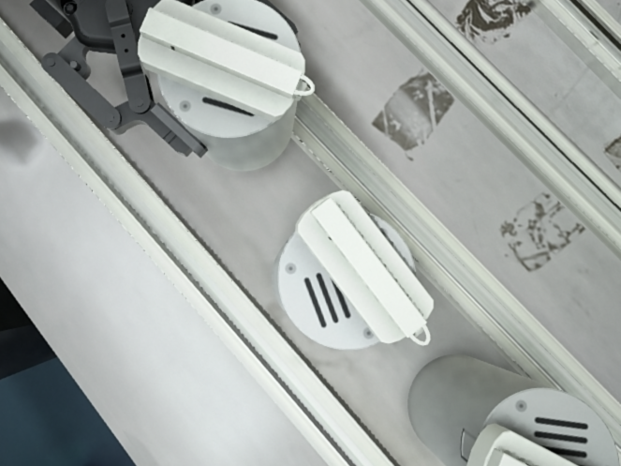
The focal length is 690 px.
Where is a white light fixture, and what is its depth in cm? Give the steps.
Pixel: (333, 247)
Edge pixels: (296, 228), (405, 337)
Size in the image = √((405 - 296)² + (337 - 228)²) = 154 px
Physical size ≈ 7.7 cm
Depth = focal length · physical size / size in the image = 690 · 7.7 / 154 = 34.5 cm
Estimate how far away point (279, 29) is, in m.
0.357
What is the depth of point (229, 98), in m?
0.331
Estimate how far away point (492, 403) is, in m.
0.369
